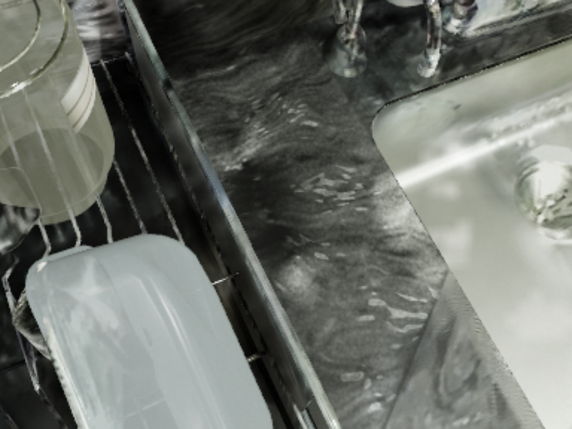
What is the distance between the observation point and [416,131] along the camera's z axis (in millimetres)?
710

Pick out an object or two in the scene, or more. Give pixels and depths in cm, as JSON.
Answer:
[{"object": "plastic tub", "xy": [170, 352], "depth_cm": 32.3}]

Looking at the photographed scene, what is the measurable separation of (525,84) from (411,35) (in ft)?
0.532

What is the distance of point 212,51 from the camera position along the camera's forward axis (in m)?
0.645

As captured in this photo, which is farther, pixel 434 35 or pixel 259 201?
pixel 259 201

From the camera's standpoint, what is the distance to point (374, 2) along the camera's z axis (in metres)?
0.691

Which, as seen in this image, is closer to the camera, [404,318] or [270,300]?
[270,300]

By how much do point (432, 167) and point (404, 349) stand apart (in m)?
0.313

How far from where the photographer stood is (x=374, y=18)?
68.0cm

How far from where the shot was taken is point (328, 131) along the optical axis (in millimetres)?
612

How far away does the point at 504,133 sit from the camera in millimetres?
794

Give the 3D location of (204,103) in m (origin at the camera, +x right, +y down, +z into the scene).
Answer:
(-0.079, -0.108, 0.619)

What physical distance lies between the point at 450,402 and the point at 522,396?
2.41 inches

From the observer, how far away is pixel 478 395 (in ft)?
1.662

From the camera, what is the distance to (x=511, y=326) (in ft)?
2.261

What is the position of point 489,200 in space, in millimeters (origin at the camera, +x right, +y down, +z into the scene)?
(250, -17, 760)

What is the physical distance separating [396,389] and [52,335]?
283mm

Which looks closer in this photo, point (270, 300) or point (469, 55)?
point (270, 300)
